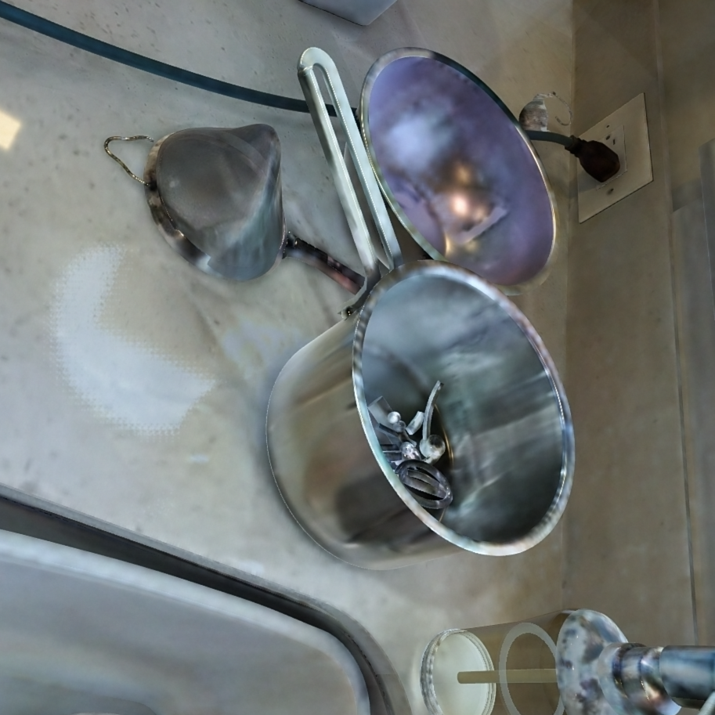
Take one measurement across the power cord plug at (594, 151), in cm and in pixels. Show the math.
Real span ≈ 2.9 cm
Edges: (582, 167), (602, 142)
Span in the image = √((602 − 582)² + (167 − 142)²) = 32 px
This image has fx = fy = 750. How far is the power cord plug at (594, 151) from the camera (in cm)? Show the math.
Depth = focal length × real span ÷ span in the image = 750 × 2.9 ÷ 32 = 68.0 cm
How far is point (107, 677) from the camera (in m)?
0.55
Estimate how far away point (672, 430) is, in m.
0.56
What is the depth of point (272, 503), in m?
0.45
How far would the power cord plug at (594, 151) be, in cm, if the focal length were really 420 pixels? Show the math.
Depth = focal length × real span ÷ span in the image = 420 × 2.9 ÷ 32 = 38.1 cm
